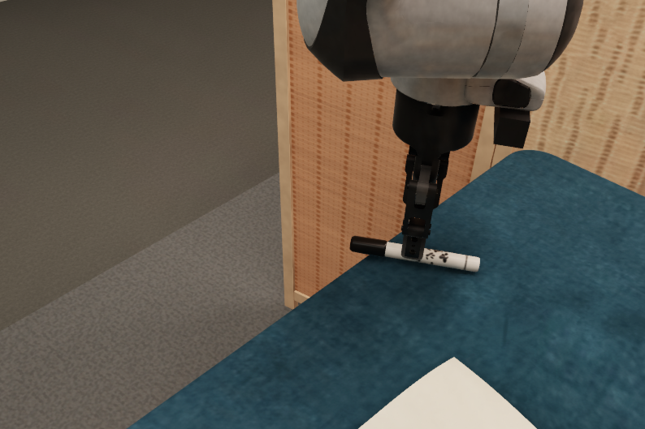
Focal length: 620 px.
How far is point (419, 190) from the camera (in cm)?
53.5
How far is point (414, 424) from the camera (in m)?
0.508
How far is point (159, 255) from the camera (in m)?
1.698
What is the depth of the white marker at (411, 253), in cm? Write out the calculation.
Actual size ≈ 14.1 cm
Edges: (350, 242), (479, 266)
Size in pixels = sqrt((479 - 350)^2 + (266 - 242)^2) = 131 px
Depth = focal length * actual size / size in pixels = 620 * 14.1 / 131 = 66.7 cm
